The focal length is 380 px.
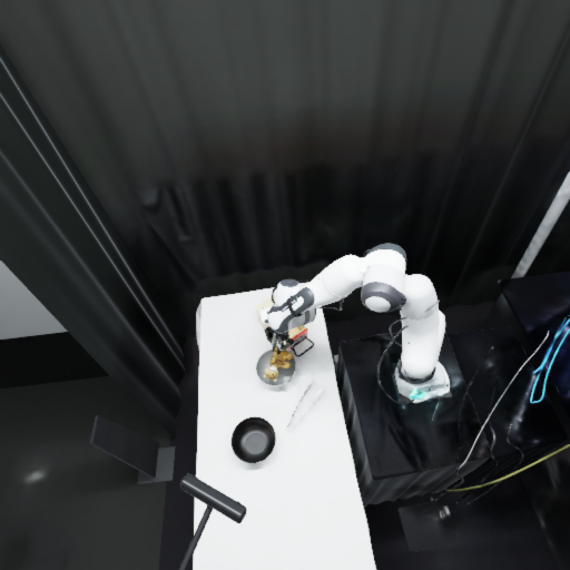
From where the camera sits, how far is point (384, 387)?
4.898 feet

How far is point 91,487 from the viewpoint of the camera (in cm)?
215.5

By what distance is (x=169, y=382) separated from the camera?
7.430 feet

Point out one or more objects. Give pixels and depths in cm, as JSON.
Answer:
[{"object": "brown striped toy tiger", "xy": [281, 360], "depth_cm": 160.5}, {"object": "black dish", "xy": [261, 443], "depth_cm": 150.2}]

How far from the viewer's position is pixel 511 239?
2118 millimetres

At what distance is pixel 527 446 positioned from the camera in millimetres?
1430

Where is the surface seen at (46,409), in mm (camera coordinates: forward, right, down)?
(2460, -1535, 798)

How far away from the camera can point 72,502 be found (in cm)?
211.5

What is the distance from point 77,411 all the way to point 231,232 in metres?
1.591

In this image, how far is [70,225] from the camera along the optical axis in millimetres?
1410

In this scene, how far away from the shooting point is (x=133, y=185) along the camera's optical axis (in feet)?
5.357

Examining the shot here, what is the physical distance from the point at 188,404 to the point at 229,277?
0.867 metres

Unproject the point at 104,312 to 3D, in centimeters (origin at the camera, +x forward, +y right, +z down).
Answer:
(158.4, -74.9, 11.3)

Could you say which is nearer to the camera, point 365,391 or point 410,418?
point 410,418

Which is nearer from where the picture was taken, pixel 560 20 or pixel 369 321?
pixel 560 20

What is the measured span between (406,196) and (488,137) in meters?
0.402

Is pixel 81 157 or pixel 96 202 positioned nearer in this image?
pixel 81 157

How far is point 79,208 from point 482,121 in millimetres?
1632
